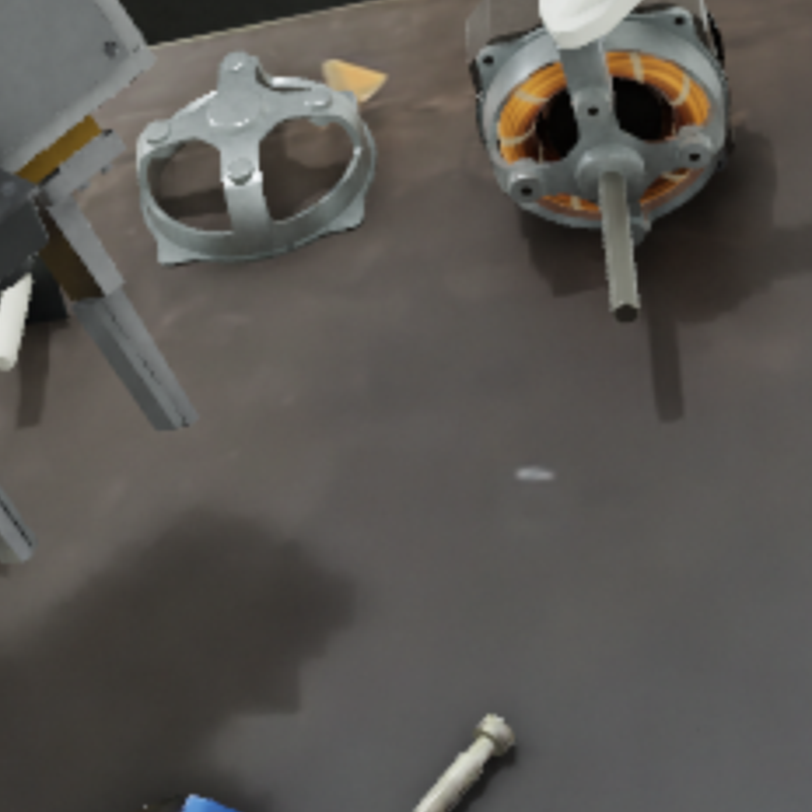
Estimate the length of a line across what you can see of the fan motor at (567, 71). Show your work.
Actual size: about 7.5 cm
Edge pixels: (469, 70), (723, 74)
Apparent size = sqrt((723 - 469)^2 + (74 - 70)^2) = 254 px
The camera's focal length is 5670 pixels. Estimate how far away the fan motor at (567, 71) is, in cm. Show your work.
Distance = focal length * actual size / apparent size = 5670 * 7.5 / 254 = 167.4 cm
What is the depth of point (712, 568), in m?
1.575
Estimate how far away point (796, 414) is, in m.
1.612
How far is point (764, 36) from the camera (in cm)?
173.5
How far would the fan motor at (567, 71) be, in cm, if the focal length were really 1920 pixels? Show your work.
Distance = focal length * actual size / apparent size = 1920 * 7.5 / 254 = 56.7 cm
